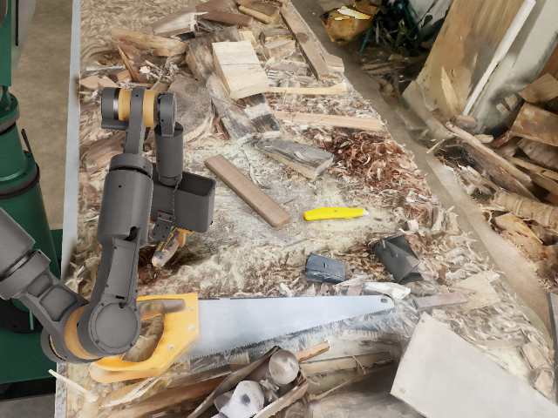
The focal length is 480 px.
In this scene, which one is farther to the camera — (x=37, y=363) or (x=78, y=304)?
(x=37, y=363)

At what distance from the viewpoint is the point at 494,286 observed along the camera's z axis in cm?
96.0

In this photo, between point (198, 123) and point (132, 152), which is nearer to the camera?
point (132, 152)

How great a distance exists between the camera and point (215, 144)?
3.882 ft

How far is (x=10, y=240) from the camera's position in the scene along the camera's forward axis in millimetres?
537

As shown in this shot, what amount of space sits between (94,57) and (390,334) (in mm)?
1105

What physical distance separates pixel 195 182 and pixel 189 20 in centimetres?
87.2

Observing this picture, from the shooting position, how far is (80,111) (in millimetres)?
1198

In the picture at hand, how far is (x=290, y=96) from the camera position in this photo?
1.325 meters

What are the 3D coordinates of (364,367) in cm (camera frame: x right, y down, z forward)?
(13.9, 25.8, 78.7)

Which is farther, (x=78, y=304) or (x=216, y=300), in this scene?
(x=216, y=300)

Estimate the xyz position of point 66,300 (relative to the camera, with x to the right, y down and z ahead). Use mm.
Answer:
(-259, 111, 589)

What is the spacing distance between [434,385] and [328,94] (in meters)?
0.883

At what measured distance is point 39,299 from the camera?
0.563 m

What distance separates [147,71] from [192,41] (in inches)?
5.74

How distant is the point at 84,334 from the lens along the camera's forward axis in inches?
21.02

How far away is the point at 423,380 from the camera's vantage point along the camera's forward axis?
2.313 feet
